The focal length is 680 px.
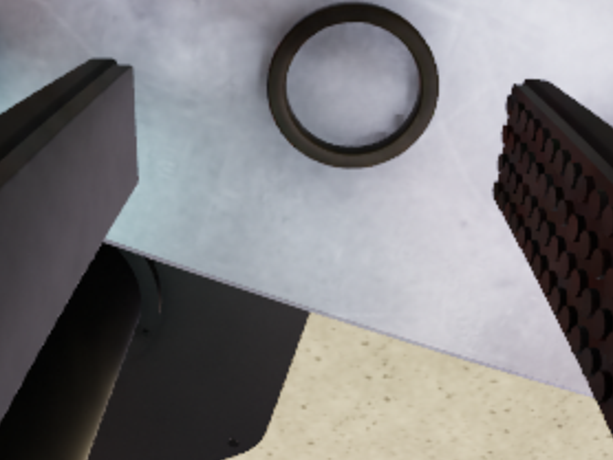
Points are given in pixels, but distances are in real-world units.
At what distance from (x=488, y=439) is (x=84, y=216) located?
1.30 meters

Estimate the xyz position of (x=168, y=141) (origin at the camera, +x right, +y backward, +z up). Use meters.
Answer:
(-0.031, -0.149, 0.020)

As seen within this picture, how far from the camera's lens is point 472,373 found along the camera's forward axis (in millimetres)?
1174

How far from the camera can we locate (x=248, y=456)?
4.184 feet

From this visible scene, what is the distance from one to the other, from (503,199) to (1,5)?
0.11 m

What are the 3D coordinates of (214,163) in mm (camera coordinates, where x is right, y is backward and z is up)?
(-20, -151, 15)

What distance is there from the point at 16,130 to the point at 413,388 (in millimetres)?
1181

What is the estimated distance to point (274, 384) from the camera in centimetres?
68.2

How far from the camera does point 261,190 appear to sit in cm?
15.4

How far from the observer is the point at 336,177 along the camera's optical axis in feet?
0.50

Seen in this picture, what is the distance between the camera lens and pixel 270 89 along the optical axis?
0.454 ft

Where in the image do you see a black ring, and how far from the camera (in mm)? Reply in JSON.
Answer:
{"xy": [395, 141], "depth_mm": 143}

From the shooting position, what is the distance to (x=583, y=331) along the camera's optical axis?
69 millimetres

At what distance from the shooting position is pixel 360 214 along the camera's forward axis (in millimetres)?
156
